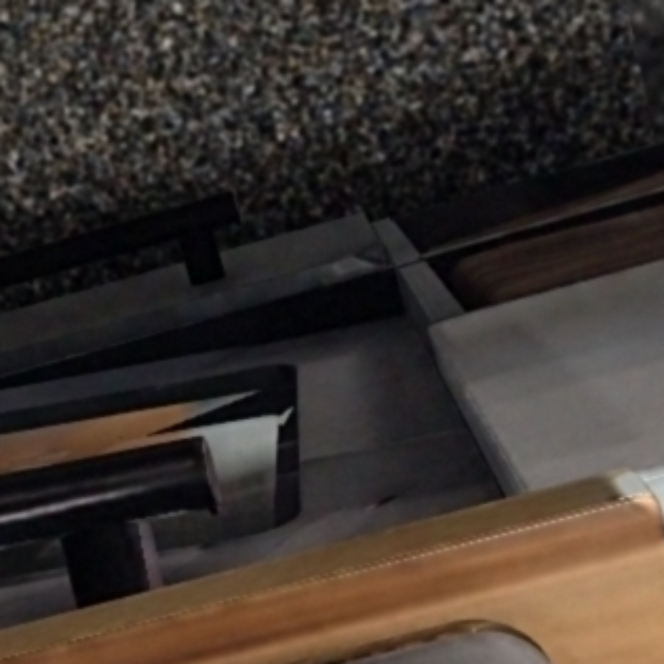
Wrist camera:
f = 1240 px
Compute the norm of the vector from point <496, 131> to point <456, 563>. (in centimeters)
about 53.9 cm
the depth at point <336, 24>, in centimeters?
about 67.1 cm
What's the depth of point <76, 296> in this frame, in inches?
about 25.6 in
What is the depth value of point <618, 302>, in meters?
about 0.282 m
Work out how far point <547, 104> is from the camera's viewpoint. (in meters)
about 0.683 m
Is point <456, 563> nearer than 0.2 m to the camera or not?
yes
